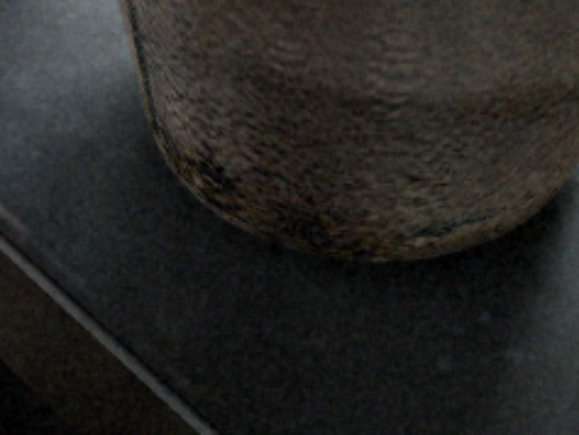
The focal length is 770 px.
Operator: Point (355, 140) or the weathered round container located at (450, 32), farther from camera?
Robot: point (355, 140)
Operator: I need to know which is nearer the camera, point (174, 199) or point (416, 160).
Robot: point (416, 160)
Operator: How much distance separates the camera from point (555, 424)? [inches] Number only.
Robot: 6.7
Operator: Any idea how far the weathered round container located at (450, 32) is from point (555, 424)? [inches] Number only.
Robot: 3.6
